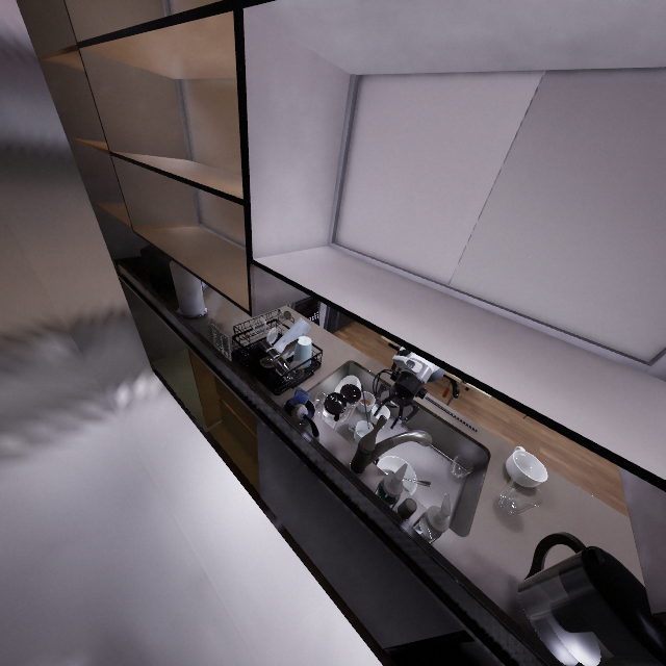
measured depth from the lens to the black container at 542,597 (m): 0.58
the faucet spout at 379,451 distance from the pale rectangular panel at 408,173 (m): 0.79
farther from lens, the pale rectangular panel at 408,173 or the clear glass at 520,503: clear glass
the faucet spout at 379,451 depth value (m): 0.77
